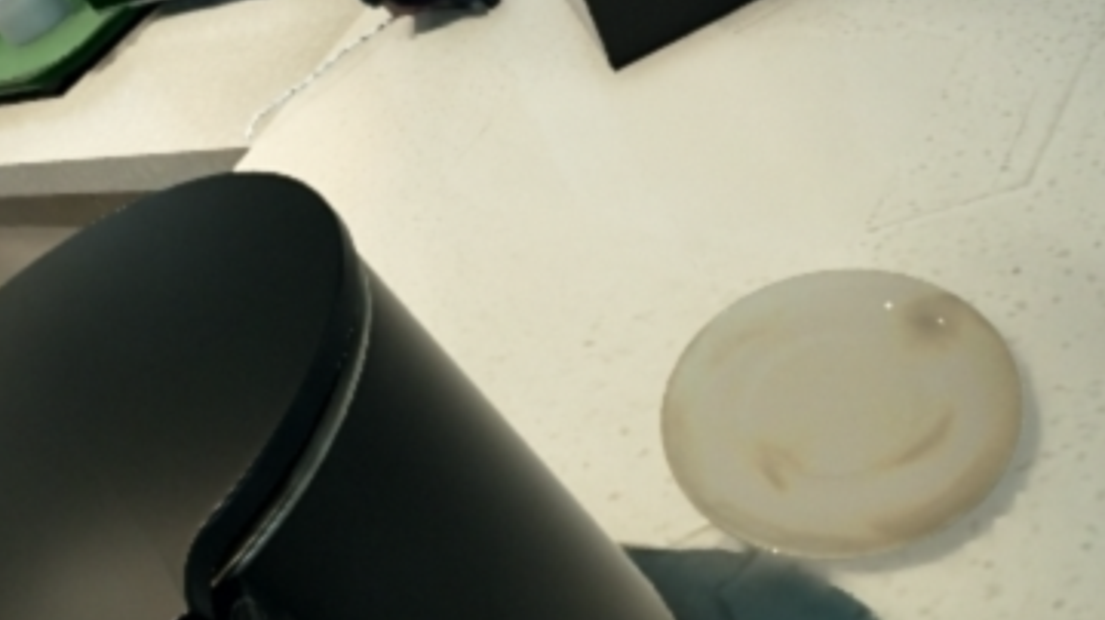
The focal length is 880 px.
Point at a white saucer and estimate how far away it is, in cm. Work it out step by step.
Pixel: (790, 397)
Endpoints: (660, 415), (1024, 415)
Span in the image = 1024 − 660 = 364 px
True span ≈ 11.5 cm
Depth = focal length × true span ÷ span in the image = 880 × 11.5 ÷ 364 = 27.8 cm
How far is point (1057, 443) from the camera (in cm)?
26.6
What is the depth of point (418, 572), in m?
0.15
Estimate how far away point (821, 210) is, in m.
0.37
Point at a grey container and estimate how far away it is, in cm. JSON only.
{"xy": [26, 16], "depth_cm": 100.2}
